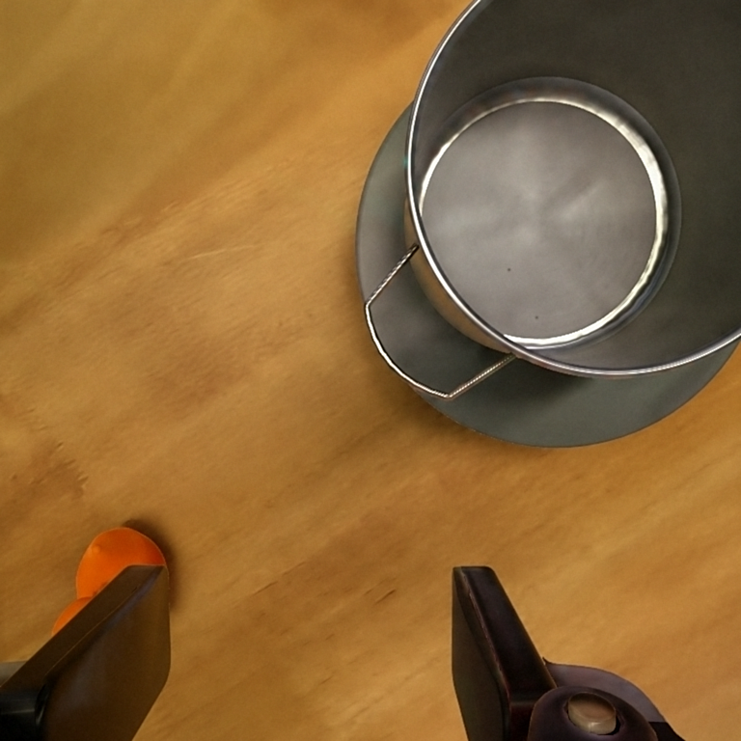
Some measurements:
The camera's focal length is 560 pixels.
The horizontal and vertical correction to target the spot at pixel (546,640) is 3.5 in right and 3.4 in down.
The camera depth at the spot at pixel (675,546) is 9.5 in.
To be level with the spot at pixel (546,640), the gripper must still advance 5.4 in.
